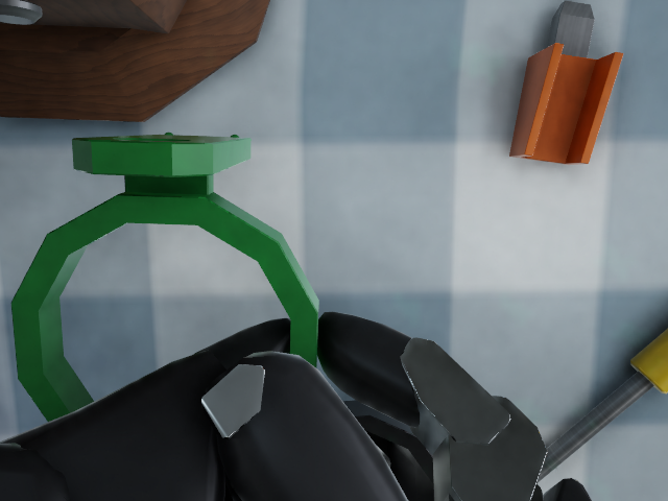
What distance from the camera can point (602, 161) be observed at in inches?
7.90

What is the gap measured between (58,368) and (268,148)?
10.1 centimetres

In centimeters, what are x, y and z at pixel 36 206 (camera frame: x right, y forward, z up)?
(-10.6, 19.4, 1.6)

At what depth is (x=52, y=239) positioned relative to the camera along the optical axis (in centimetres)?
11.6

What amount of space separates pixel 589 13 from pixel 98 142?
165mm

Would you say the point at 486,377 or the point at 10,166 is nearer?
the point at 10,166

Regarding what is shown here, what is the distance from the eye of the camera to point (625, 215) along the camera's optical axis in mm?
204

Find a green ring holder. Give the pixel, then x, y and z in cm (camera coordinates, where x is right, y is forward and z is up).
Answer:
[187, 169], at (-2.6, 9.9, 1.4)

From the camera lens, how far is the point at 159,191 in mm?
118

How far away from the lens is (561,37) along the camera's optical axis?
18.5 cm

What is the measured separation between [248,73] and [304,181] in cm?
4.1

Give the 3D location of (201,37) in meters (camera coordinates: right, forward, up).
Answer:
(-0.042, 0.175, 0.068)

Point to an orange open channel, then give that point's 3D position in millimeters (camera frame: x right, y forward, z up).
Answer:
(554, 121), at (75, 192, 44)

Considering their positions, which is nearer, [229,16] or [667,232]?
[229,16]

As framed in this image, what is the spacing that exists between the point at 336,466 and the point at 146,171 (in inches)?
2.46

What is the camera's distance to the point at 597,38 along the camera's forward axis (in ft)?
0.63

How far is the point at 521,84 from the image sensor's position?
0.20 metres

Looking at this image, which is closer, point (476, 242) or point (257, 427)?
point (257, 427)

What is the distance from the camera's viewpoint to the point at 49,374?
4.89 inches
